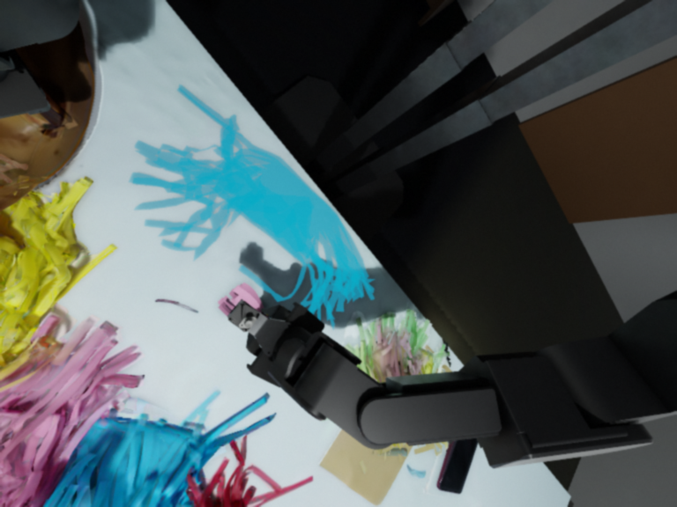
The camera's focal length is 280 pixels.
1. From the camera, how far is the black phone at (458, 463)? (Unit: metres) Tell me briefly.
0.628 metres.
2. From the camera, how far is the surface at (383, 125)? (Unit: metres) Tell me briefly.
0.594 metres.
3. From the camera, how far is the surface at (44, 353)? (Unit: metres) Tell me briefly.
0.337 metres.
